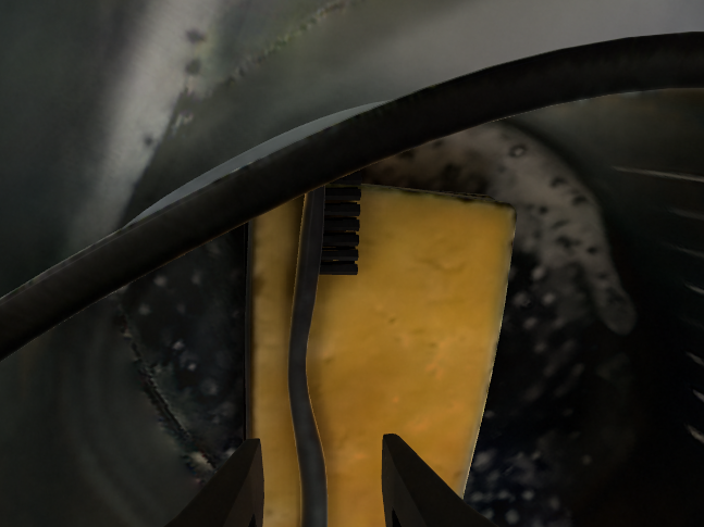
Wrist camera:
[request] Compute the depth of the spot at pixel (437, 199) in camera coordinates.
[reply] 5.7 inches.
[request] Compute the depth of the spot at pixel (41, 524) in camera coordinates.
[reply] 5.5 inches.
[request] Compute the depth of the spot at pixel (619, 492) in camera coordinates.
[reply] 8.0 inches.
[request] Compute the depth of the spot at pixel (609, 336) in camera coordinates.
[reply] 7.7 inches.
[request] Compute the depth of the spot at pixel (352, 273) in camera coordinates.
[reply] 5.5 inches.
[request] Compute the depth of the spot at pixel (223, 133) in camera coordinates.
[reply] 6.0 inches.
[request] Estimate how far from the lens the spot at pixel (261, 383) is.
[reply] 5.8 inches.
